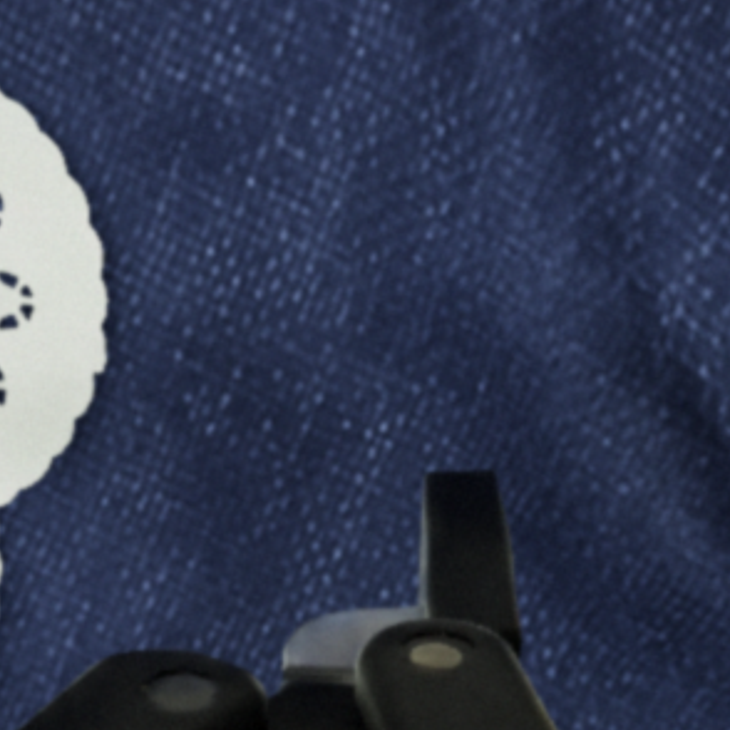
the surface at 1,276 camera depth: 13 inches
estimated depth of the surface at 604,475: 13 inches
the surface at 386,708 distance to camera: 5 inches
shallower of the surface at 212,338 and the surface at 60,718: the surface at 60,718
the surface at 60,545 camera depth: 14 inches
